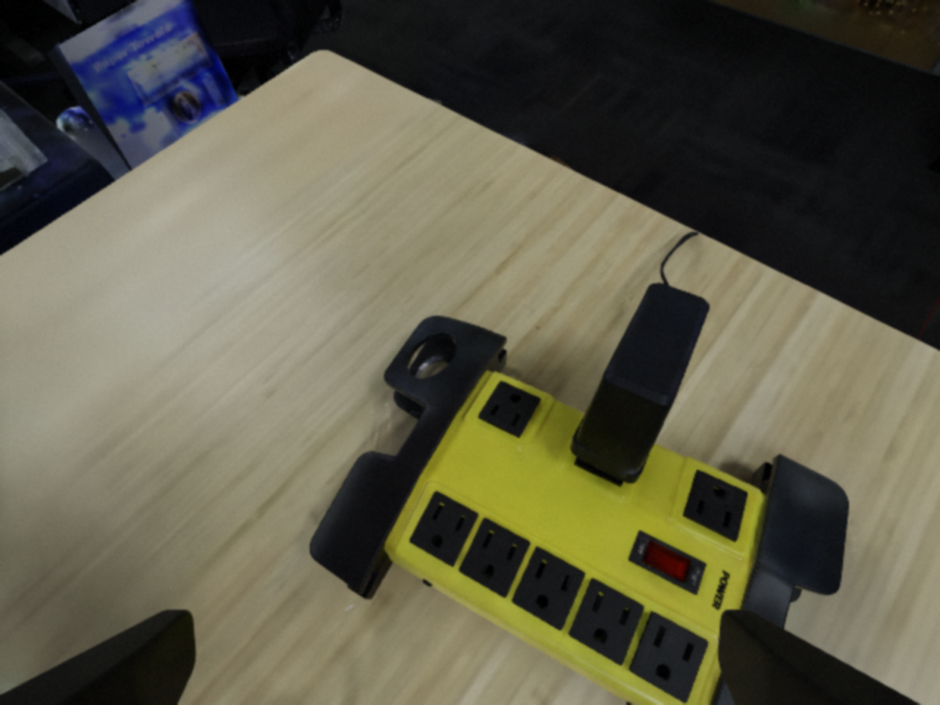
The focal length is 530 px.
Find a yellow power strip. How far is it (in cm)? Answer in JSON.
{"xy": [583, 589], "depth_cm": 24.8}
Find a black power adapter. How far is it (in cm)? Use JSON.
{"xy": [636, 423], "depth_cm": 22.8}
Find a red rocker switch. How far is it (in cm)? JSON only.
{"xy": [682, 567], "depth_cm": 24.8}
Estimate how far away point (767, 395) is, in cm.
33.4
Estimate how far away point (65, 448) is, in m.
0.348
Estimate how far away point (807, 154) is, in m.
1.587
